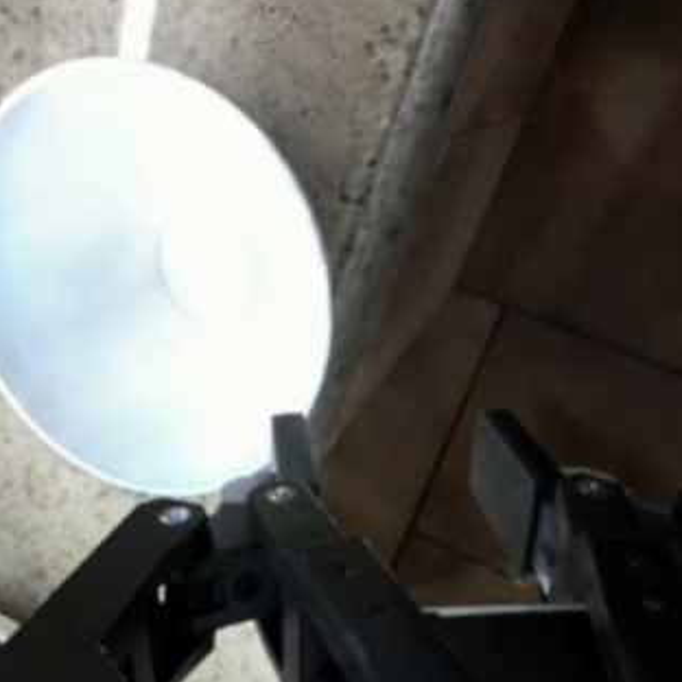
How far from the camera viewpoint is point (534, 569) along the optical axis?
0.463 feet

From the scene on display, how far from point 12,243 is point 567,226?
0.927 metres

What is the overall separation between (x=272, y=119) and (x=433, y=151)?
5.4cm

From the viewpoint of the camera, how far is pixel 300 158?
24.7cm

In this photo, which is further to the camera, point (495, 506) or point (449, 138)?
point (449, 138)

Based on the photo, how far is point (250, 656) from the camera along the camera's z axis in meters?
0.315

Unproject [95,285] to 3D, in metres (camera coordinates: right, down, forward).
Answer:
(-0.090, -0.019, 0.258)

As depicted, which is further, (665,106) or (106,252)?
(665,106)

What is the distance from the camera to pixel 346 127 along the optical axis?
24.0 cm

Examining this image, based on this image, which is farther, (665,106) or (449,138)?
(665,106)

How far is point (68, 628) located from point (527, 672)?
5.8cm

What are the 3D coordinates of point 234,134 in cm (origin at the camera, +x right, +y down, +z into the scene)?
(-2.9, -5.4, 20.0)

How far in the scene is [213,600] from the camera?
0.381ft

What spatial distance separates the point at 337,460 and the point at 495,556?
126 millimetres

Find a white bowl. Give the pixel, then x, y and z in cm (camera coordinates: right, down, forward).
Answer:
[97, 320], at (-9.0, -0.7, 25.8)

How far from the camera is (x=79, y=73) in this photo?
19.6 centimetres

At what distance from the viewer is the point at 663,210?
3.334ft

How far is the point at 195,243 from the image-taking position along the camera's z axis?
0.853 feet
